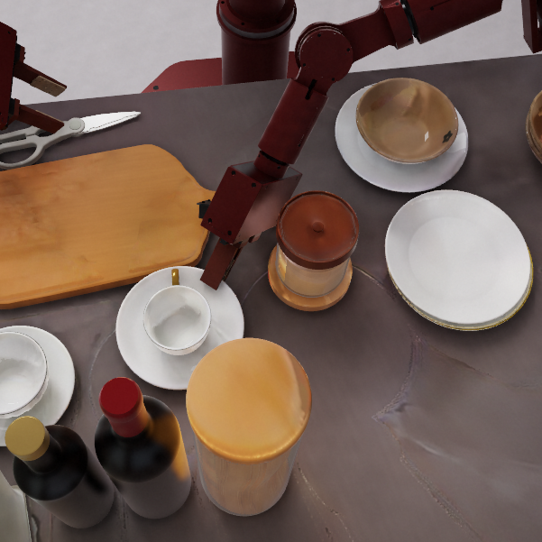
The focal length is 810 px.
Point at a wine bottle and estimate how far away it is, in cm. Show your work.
Position in the image: (155, 469)
Endpoints: (97, 458), (181, 437)
Span in the image = √((181 − 97)² + (458 − 437)²) = 87 px
True span ≈ 7.1 cm
Depth = focal length × true span / span in the image = 810 × 7.1 / 87 = 66.1 cm
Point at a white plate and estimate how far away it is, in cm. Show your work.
Position in the image: (437, 244)
Endpoints: (404, 204), (510, 309)
Span in the image = √((510 − 404)² + (309 − 204)²) = 149 px
True span ≈ 17.7 cm
Depth = focal length × true span / span in the image = 810 × 17.7 / 149 = 96.2 cm
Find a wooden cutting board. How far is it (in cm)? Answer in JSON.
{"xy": [15, 259], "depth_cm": 96.7}
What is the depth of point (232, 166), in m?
0.86
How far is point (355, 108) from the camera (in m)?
1.10
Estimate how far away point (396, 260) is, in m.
0.97
